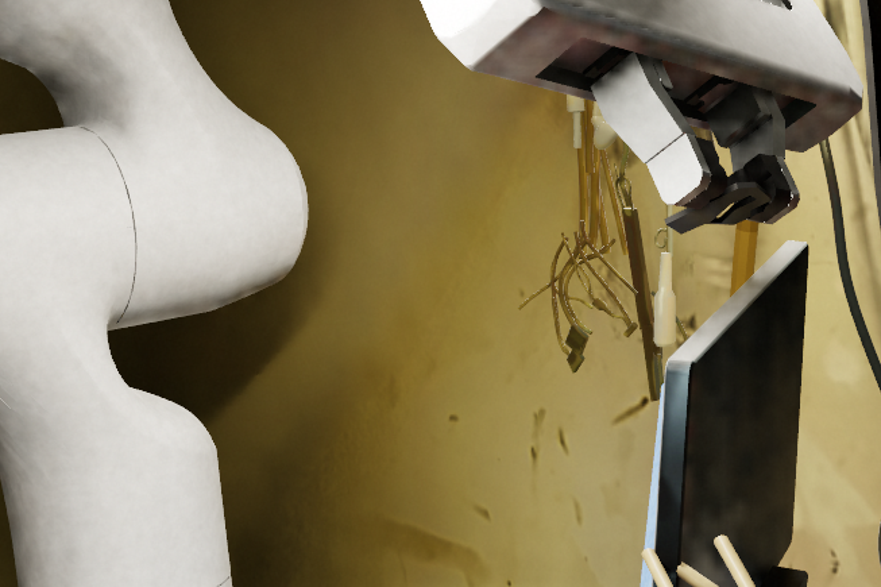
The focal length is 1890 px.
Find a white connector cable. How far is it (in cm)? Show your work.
Pixel: (667, 331)
Opposite edges: (665, 228), (665, 346)
Span in pixels = 346 - 228 = 118 px
Actual span ≈ 5.9 cm
Depth = focal length · actual span / span in pixels = 1890 · 5.9 / 118 = 94.5 cm
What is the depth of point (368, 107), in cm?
110.8
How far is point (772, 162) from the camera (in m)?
0.642
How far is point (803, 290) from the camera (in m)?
0.756
